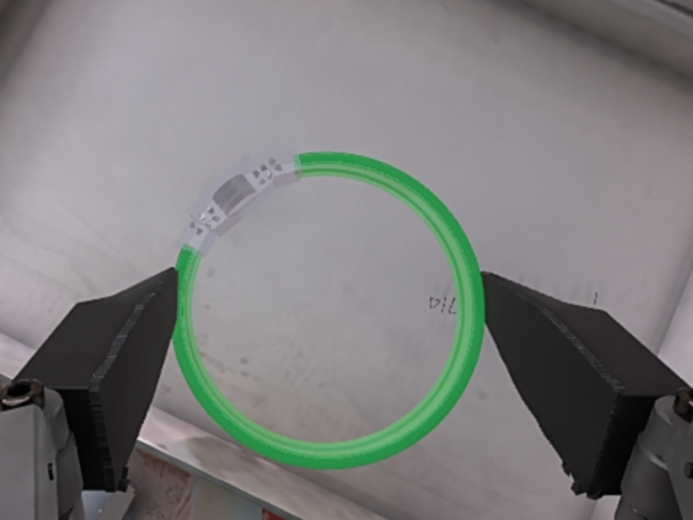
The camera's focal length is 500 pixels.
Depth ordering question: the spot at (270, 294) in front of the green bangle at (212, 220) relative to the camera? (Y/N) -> N
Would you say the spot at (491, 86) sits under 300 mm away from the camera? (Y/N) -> Y
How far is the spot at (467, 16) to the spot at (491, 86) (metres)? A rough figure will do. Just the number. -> 0.03
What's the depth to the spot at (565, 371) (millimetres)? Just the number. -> 92
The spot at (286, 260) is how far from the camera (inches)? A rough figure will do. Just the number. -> 8
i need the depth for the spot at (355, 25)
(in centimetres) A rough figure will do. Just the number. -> 20
